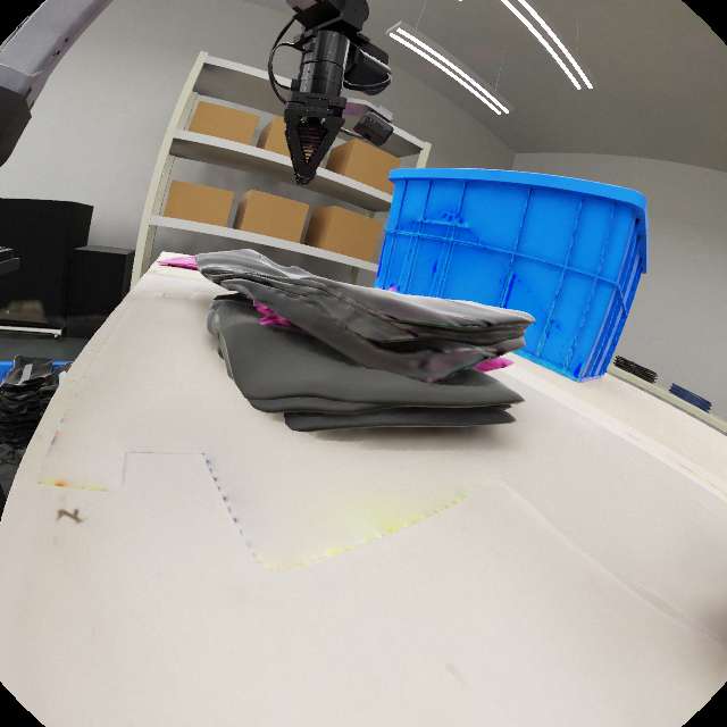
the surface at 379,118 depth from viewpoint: 0.317 m
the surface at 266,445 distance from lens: 0.099 m
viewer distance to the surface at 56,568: 0.034 m
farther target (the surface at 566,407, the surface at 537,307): the surface at 537,307
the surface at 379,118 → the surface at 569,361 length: 0.432 m
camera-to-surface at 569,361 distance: 0.446 m
